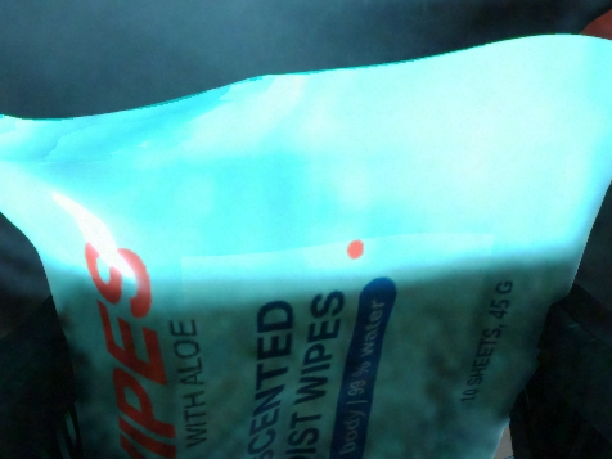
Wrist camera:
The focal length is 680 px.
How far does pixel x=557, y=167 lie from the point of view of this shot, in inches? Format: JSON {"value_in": 3.2}
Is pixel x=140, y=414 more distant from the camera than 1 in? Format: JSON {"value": true}
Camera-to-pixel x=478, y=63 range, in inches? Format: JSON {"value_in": 2.9}
